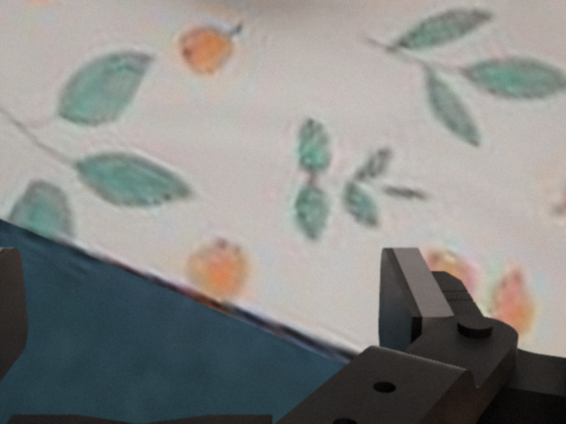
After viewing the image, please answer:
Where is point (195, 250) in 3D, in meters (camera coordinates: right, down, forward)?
(-0.035, 0.015, 0.307)

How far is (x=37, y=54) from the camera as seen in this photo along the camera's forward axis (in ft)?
1.064

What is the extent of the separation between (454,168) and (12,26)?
19.5cm

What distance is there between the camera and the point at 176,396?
0.970 ft

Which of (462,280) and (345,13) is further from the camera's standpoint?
(345,13)

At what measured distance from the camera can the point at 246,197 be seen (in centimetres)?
31.2

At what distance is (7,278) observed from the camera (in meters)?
0.146

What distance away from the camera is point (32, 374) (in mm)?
297

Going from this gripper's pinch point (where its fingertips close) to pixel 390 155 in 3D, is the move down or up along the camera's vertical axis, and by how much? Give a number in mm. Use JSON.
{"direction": "up", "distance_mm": 39}

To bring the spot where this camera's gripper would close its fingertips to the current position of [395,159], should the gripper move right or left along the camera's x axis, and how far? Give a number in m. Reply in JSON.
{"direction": "right", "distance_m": 0.063}

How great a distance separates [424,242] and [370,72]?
75 mm

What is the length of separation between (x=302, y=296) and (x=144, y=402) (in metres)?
0.073

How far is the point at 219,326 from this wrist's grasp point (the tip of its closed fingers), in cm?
14.8

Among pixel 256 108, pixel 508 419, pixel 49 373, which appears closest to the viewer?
pixel 508 419

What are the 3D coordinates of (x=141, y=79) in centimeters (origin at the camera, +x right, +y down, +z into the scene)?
(-5.9, -5.6, 32.3)

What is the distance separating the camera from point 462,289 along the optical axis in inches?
5.45

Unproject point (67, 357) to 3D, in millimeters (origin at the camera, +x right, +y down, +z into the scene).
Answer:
(-83, 56, 298)

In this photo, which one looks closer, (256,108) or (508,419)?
(508,419)

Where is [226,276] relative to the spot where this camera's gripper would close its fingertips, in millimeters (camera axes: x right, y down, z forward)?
(-6, 9, 148)

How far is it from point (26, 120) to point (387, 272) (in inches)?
8.68

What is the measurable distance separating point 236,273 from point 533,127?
13.8 cm

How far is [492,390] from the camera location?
9.9cm

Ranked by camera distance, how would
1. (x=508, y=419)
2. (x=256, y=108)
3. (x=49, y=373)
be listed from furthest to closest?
(x=256, y=108), (x=49, y=373), (x=508, y=419)

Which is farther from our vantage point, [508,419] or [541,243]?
[541,243]

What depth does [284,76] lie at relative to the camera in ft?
1.062

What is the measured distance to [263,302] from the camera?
0.995ft

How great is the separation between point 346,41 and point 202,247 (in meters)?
0.107
